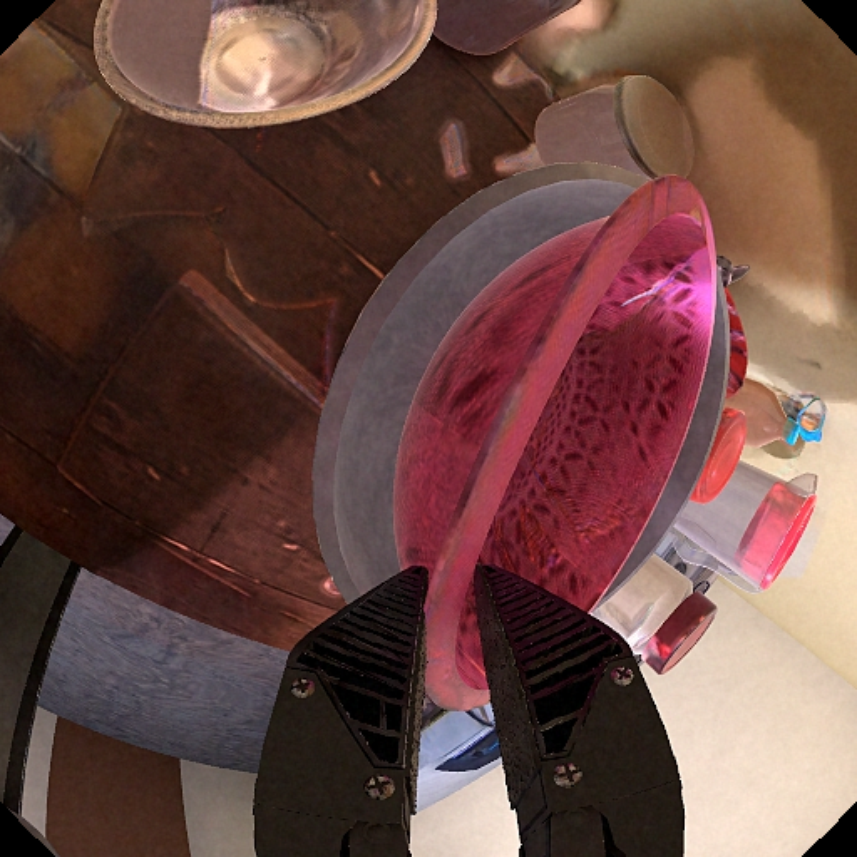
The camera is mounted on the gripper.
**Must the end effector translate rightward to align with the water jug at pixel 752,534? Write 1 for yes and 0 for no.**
1

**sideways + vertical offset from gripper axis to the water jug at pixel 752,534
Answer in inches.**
right 13.1 in, then down 4.9 in

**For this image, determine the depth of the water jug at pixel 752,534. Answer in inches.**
roughly 11.9 in

